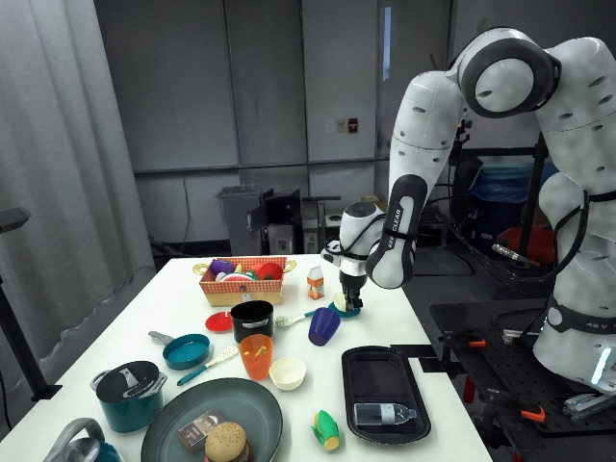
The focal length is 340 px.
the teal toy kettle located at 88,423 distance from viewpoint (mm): 549
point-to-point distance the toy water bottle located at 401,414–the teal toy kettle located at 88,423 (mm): 542
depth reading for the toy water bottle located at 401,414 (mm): 642
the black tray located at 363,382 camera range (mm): 757
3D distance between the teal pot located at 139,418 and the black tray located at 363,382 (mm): 461
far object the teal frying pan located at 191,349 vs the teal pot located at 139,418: teal frying pan
